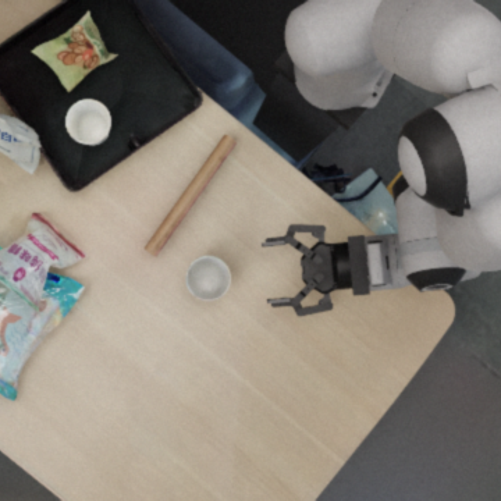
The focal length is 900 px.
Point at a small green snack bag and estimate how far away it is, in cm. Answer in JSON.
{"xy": [64, 57], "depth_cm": 151.4}
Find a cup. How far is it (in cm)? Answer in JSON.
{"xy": [209, 284], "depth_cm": 153.2}
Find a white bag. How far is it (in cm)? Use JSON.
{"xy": [10, 130], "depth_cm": 139.7}
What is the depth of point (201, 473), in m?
1.544
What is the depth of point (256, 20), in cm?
222.6
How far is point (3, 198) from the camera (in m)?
1.538
